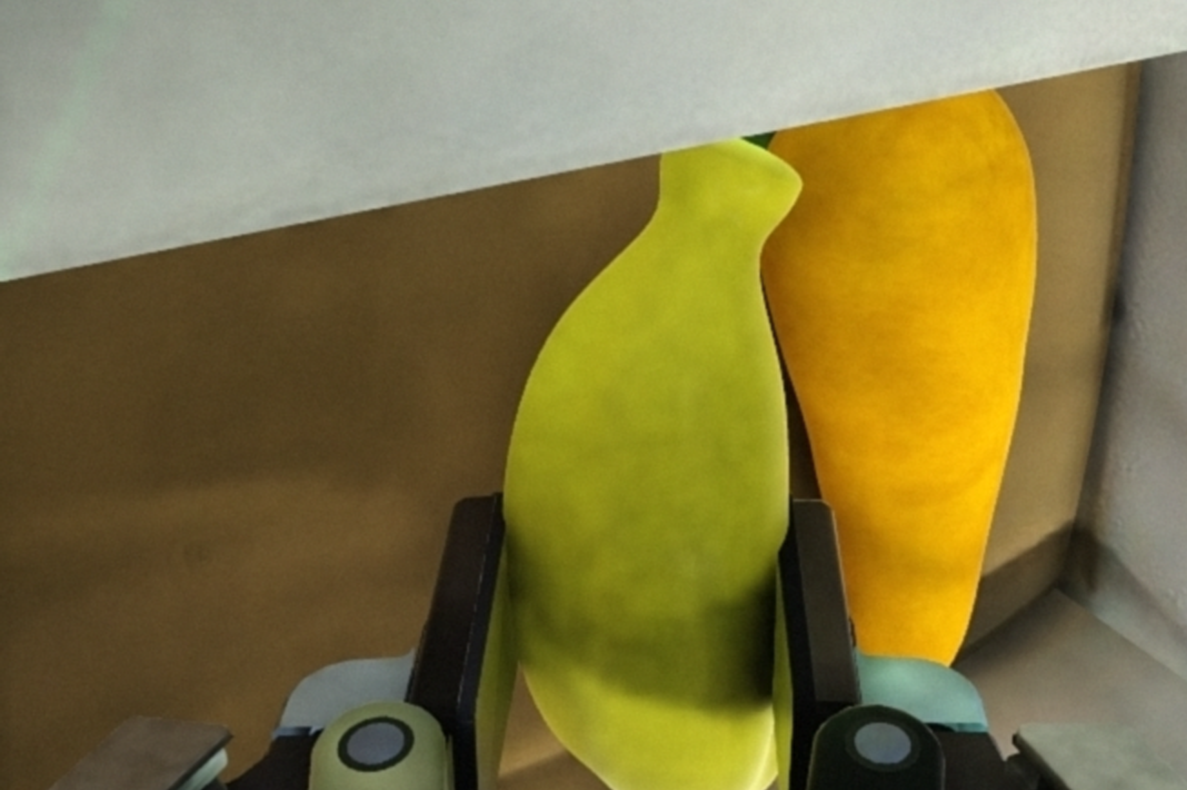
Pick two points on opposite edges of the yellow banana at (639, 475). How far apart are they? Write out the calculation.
Physical size ~ 3.2 cm
Edges: (505, 470), (788, 481)
Apparent size = sqrt((788 - 505)**2 + (481 - 470)**2) = 283 px
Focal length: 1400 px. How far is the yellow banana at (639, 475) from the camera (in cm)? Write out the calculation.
Depth = focal length * physical size / apparent size = 1400 * 3.2 / 283 = 15.8 cm
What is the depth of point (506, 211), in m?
0.187
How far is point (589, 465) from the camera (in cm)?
14.5
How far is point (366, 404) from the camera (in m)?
0.184
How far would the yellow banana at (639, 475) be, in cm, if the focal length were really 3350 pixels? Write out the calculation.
Depth = focal length * physical size / apparent size = 3350 * 3.2 / 283 = 37.9 cm
